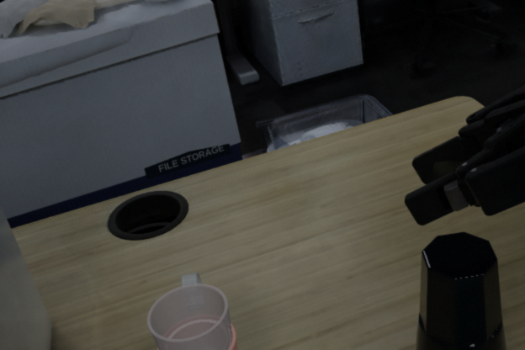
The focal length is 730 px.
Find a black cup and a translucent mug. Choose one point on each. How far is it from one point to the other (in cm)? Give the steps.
Black cup: at (447, 300), depth ≈ 51.7 cm
Translucent mug: at (177, 324), depth ≈ 58.7 cm
Offset in the image plane ≈ 20.8 cm
Depth offset = 58.7 - 51.7 = 7.0 cm
Total distance = sqrt(offset in the image plane^2 + depth offset^2) = sqrt(20.8^2 + 7.0^2) = 21.9 cm
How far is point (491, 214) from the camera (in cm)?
42.2
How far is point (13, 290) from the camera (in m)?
0.606
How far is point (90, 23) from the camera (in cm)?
107.9
